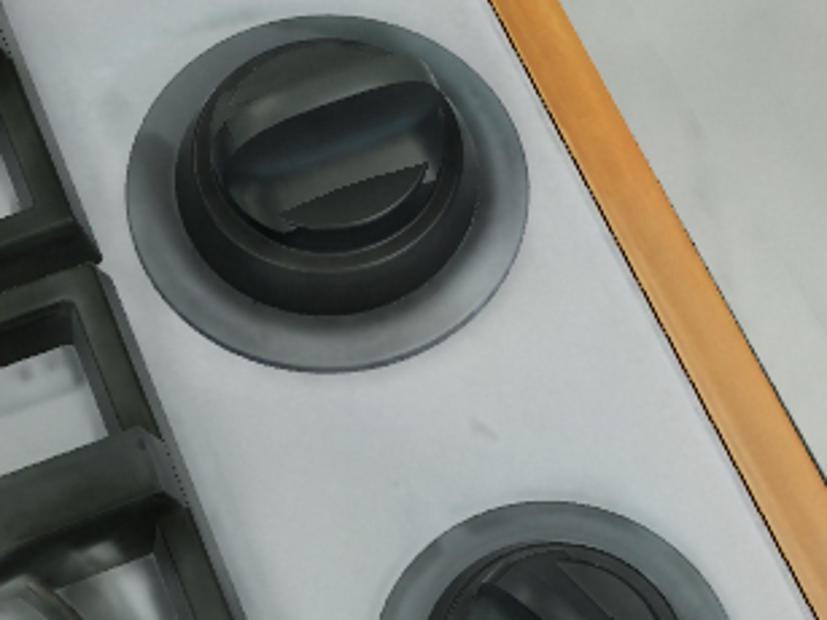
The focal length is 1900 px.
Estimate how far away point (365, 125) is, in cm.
26.4
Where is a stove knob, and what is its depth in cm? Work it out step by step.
Pixel: (332, 184)
Opposite edges: (175, 176), (478, 176)
Span in the image = 478 − 175 = 303 px
Physical span ≈ 4.4 cm
Depth = focal length × physical span ÷ span in the image = 1900 × 4.4 ÷ 303 = 27.6 cm
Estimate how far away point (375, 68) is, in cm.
25.9
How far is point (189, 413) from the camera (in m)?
0.269
